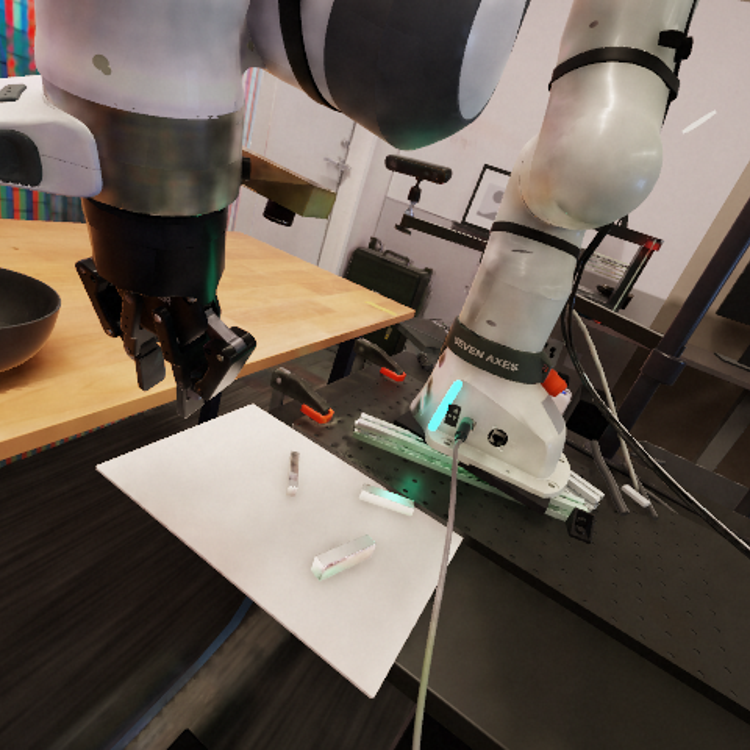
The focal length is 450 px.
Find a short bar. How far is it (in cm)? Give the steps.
Location: (339, 561)
Edge pixels: (312, 570), (374, 542)
Apparent size = sqrt((374 - 312)^2 + (570 - 542)^2) = 68 px
Actual size ≈ 6.1 cm
Depth = focal length * actual size / apparent size = 450 * 6.1 / 68 = 40.4 cm
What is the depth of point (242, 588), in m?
0.34
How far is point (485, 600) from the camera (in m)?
0.41
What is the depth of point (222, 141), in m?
0.21
